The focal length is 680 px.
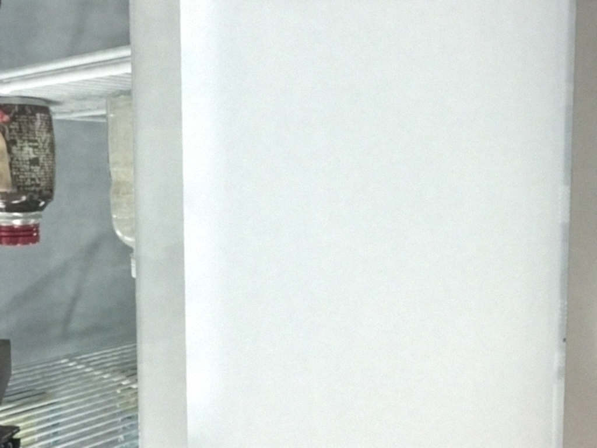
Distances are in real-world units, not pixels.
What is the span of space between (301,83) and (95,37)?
1.841 ft

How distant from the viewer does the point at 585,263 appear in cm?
59.2

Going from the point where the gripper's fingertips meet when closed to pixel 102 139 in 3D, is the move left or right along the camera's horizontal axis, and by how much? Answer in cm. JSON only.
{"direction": "left", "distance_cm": 16.6}

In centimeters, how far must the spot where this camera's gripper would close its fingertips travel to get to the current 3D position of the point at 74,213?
64.5

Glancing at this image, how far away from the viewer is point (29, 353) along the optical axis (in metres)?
0.773

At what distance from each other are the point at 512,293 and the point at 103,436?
0.564m

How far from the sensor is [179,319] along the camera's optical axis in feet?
0.955

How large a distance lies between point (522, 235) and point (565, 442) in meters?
0.211

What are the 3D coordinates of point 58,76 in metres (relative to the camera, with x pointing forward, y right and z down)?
(0.441, -0.157, -0.096)

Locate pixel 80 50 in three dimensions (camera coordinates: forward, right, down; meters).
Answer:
(0.801, -0.258, -0.206)

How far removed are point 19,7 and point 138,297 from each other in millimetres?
556

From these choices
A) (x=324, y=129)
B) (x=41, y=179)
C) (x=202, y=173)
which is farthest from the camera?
(x=41, y=179)

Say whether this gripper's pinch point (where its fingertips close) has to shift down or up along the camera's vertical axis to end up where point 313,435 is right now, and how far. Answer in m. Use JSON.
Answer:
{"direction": "down", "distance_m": 0.125}

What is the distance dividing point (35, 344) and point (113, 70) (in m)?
0.482

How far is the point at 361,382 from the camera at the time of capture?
1.269 ft

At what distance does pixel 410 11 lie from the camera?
0.405 metres

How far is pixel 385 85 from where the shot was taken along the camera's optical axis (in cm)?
39.0

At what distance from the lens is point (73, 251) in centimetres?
80.7

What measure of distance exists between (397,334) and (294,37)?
0.190 meters

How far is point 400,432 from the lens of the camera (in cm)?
42.2

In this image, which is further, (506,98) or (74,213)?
(74,213)

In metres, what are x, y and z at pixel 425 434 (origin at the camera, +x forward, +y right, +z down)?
(0.445, 0.084, 0.139)

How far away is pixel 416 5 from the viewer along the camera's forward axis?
410 millimetres

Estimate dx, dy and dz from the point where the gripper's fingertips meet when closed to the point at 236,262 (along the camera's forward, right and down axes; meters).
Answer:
(0.118, 0.047, 0.031)

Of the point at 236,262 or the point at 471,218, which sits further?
the point at 471,218

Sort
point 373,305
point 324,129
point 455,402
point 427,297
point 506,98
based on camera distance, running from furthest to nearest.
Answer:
point 506,98
point 455,402
point 427,297
point 373,305
point 324,129
